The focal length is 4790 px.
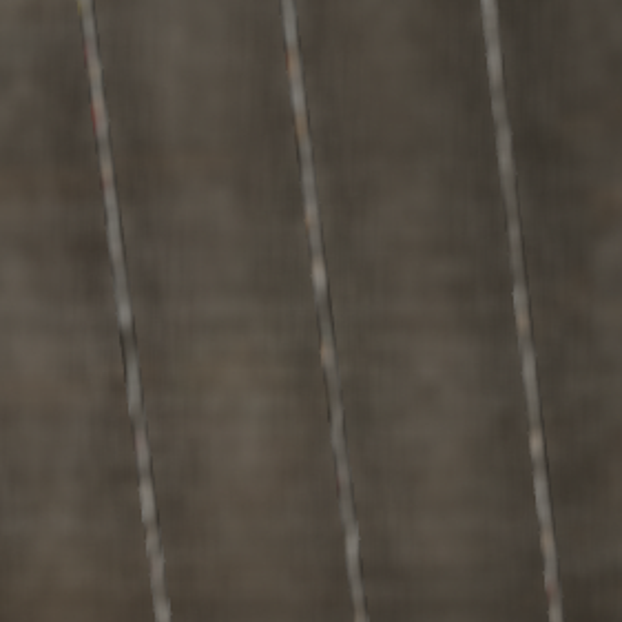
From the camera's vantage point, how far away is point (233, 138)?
57.4 centimetres

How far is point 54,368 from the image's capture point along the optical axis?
0.589 meters

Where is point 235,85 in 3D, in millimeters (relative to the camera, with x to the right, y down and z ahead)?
(-9, -27, 571)

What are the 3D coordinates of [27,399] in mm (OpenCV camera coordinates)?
(-35, 11, 591)

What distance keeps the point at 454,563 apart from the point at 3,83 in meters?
0.087

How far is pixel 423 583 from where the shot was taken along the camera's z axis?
0.605 metres

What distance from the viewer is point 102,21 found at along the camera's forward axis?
0.566 m

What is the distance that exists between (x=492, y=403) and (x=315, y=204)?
0.133 feet

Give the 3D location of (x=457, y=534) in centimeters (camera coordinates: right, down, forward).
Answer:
(1.8, 2.8, 60.2)

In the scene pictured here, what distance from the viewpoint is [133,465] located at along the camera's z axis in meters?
0.596

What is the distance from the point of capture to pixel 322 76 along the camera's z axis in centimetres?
57.0

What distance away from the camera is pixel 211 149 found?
57.5 centimetres

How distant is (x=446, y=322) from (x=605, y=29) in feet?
0.144

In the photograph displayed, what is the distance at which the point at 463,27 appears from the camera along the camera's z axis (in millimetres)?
568

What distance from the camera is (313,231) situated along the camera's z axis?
1.868 ft
